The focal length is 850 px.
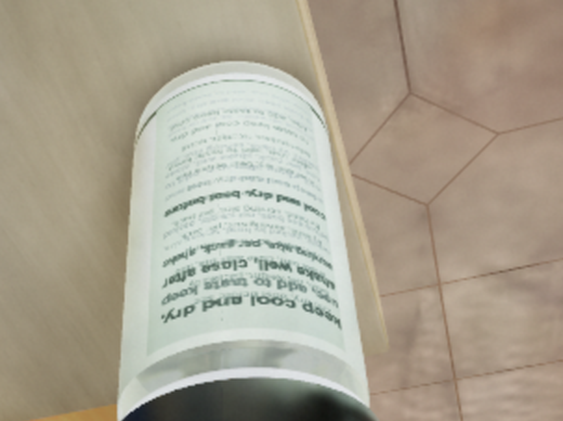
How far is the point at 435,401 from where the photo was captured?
6.727 feet

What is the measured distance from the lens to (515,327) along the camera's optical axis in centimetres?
185.6

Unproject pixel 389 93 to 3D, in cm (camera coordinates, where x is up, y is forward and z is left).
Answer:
(18.0, 138.6, -16.6)

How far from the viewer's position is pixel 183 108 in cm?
19.0

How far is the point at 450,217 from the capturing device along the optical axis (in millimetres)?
1599

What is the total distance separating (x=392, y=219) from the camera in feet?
5.22

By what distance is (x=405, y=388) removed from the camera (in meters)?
2.00

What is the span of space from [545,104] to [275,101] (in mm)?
1315

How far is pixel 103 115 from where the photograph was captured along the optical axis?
20.9cm

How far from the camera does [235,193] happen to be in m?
0.17

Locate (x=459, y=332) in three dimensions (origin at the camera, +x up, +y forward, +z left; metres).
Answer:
(-0.266, 1.857, -0.381)

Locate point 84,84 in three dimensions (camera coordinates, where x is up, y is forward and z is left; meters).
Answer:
(0.030, 0.202, 0.047)

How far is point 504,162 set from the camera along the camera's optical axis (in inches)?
59.51
